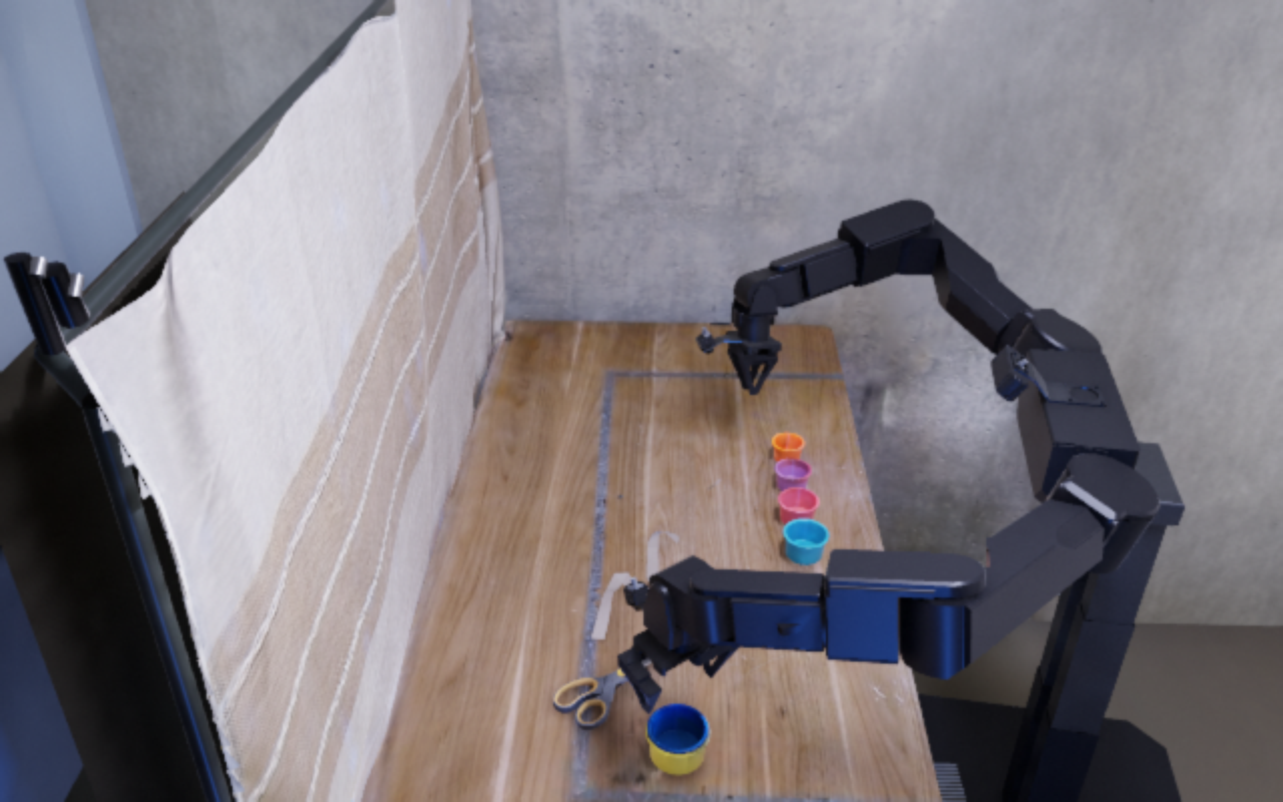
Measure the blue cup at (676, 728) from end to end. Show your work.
Actual span ≈ 7.8 cm
Edges: (648, 728), (707, 728)
Span in the image = 707 − 648 = 59 px
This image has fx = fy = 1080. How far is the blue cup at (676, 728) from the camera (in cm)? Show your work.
Distance from the camera = focal length × actual span ÷ span in the image = 1080 × 7.8 ÷ 59 = 142.8 cm
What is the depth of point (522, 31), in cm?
210.8
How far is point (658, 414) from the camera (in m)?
2.114
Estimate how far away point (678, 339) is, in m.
2.363
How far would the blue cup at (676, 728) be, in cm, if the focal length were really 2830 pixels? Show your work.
Distance from the camera = focal length × actual span ÷ span in the image = 2830 × 7.8 ÷ 59 = 374.1 cm
